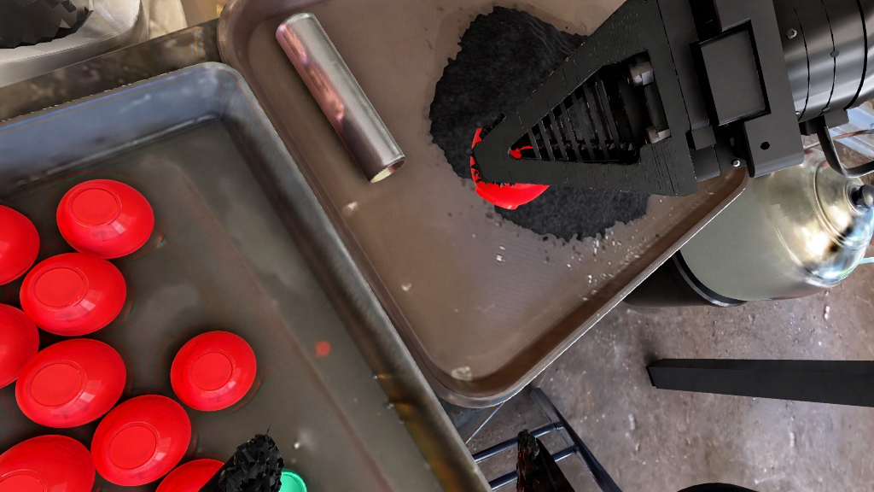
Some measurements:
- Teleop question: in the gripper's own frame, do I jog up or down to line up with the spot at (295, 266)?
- To aim directly at the spot at (295, 266), the end effector must shift, in its own frame, down.
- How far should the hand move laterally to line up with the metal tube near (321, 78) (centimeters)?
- I'd say 6.2 cm to the left.
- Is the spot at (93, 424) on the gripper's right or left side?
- I'd say left.
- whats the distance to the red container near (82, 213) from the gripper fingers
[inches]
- My estimate: 8.1 in.
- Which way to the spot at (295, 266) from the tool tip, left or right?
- I'd say left.
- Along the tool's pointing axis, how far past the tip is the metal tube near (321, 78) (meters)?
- Around 0.228 m forward.
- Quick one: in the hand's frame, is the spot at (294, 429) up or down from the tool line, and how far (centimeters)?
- For the arm to point straight at the spot at (294, 429), its up/down shift in the end effector's frame is 12.6 cm down.
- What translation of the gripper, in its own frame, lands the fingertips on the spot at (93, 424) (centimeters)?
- It's 15.8 cm to the left, 9.5 cm down and 7.9 cm forward.
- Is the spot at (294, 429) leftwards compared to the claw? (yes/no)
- Yes.
